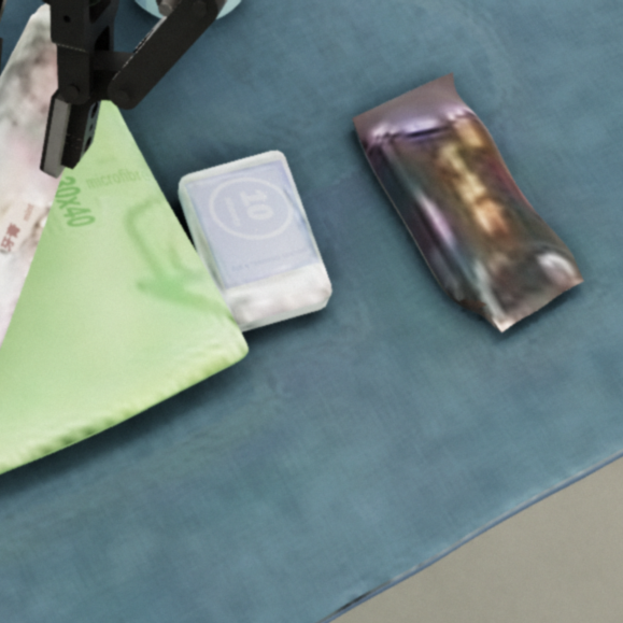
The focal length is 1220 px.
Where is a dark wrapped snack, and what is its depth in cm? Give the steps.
Pixel: (499, 263)
Opposite edges: (398, 96), (532, 313)
Apparent size = √((532 - 398)² + (313 - 96)²) = 255 px
Actual size ≈ 12.1 cm
Distance = focal length · actual size / apparent size = 1220 · 12.1 / 255 = 57.9 cm
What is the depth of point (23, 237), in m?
0.463
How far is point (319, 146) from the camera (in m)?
0.582
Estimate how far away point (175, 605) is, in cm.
51.3
